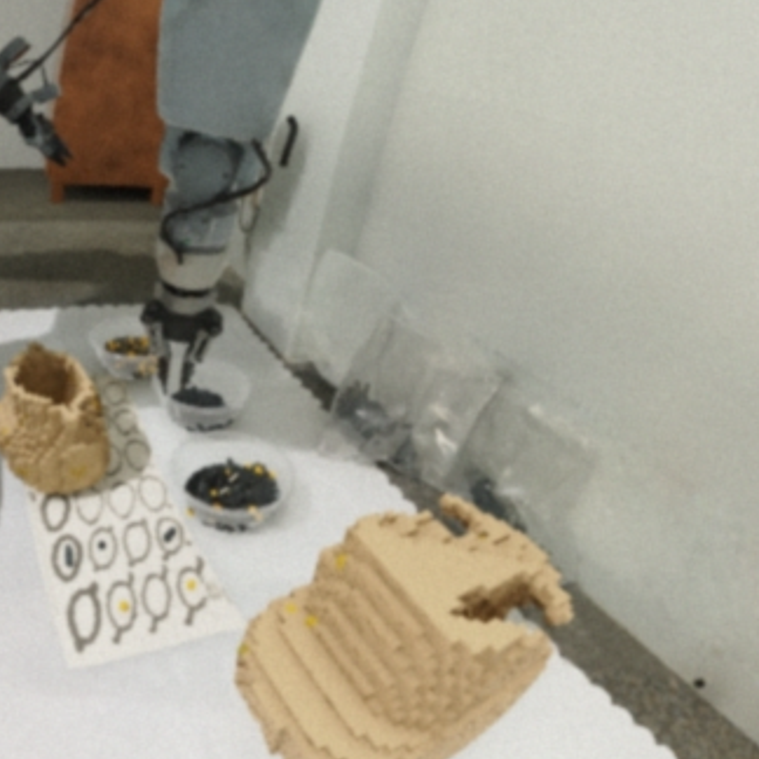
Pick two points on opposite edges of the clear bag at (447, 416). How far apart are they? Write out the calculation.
Actual span ≈ 18.4 cm
Endpoints: (419, 477), (475, 360)
Span in the image = √((475 - 419)² + (477 - 360)²) = 130 px
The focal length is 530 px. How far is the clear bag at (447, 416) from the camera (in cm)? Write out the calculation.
Distance from the camera = focal length · actual span / span in the image = 530 · 18.4 / 130 = 75.0 cm
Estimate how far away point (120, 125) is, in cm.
151.6
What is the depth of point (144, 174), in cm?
166.3
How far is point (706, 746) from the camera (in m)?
0.420
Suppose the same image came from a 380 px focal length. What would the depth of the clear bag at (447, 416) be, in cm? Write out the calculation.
Distance from the camera = focal length · actual span / span in the image = 380 · 18.4 / 130 = 53.8 cm
